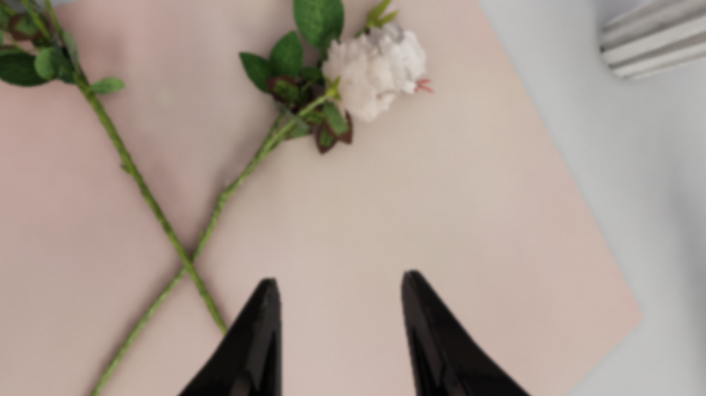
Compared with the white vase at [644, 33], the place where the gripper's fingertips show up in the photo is lower.
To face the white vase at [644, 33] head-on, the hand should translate 0.339 meters to the right and 0.028 meters up.
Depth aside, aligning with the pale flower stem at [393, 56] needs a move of 0.051 meters to the right and 0.028 meters up.
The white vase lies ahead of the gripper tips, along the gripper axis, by 0.290 meters.
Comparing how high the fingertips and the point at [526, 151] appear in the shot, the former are lower.
